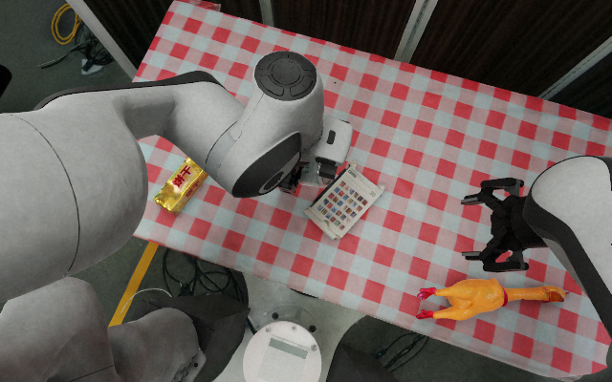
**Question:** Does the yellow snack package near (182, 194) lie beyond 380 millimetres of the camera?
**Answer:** Yes

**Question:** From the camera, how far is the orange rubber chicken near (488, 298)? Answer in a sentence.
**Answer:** I'd say 741 millimetres.

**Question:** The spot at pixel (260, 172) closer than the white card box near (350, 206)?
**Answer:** Yes

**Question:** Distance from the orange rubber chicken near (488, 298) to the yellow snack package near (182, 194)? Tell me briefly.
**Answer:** Close to 667 millimetres.

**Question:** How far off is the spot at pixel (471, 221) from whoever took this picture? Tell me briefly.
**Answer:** Roughly 844 millimetres from the viewpoint.

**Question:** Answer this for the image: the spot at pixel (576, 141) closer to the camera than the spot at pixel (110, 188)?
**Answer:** No

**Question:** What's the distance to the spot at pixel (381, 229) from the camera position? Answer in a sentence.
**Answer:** I'd say 836 millimetres.

